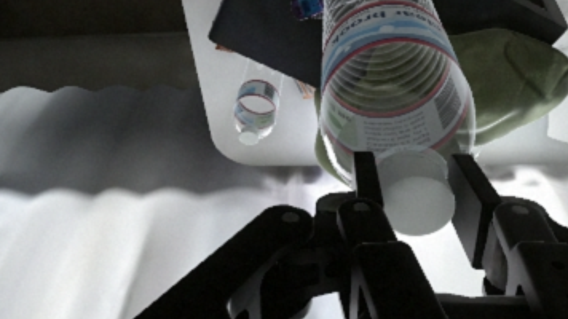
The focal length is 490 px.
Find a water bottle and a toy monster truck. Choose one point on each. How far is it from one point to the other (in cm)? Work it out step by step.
Water bottle: pixel (372, 93), depth ≈ 17.6 cm
Toy monster truck: pixel (311, 10), depth ≈ 50.0 cm
Gap across the image ≈ 10.0 cm
Depth gap = 50.0 - 17.6 = 32.4 cm
Distance = sqrt(gap across the image^2 + depth gap^2) = sqrt(10.0^2 + 32.4^2) = 33.9 cm
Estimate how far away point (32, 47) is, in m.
1.623
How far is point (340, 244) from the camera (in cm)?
12.3
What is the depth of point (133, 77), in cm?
144.3
